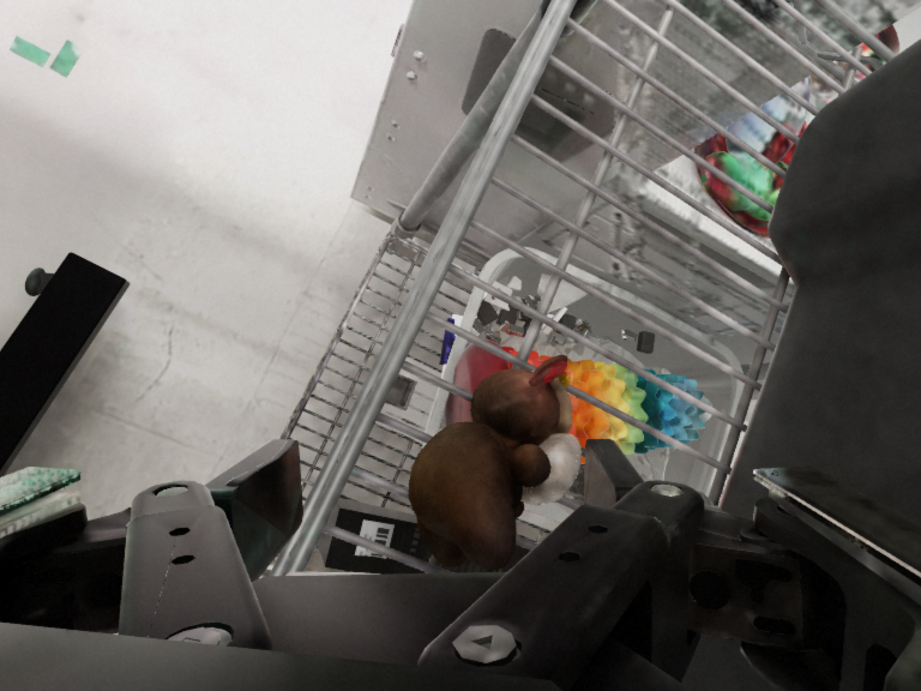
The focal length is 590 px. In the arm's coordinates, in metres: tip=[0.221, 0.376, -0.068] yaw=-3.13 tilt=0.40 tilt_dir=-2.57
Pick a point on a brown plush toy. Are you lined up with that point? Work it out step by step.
Brown plush toy: at (487, 479)
Going straight down, the gripper lands at: (419, 461)
Gap right in the picture: about 0.016 m
Gap up in the picture: about -0.004 m
Picture right, in the arm's axes = (cos(yaw), sin(yaw)) = (cos(-3.13), sin(-3.13)) = (-1.000, -0.012)
Picture up, in the arm's axes = (-sin(yaw), cos(yaw)) = (0.012, -1.000)
Move = gap right * picture right + gap up * picture up = 0.016 * (-1.000, -0.012) + (-0.004) * (0.012, -1.000) = (-0.016, 0.004) m
Target = tip + move = (0.221, 0.376) + (-0.016, 0.004) = (0.205, 0.380) m
Length of the move = sqrt((-0.016)^2 + 0.004^2) = 0.016 m
Lined up (within 0.02 m)? 0.016 < 0.02, so yes
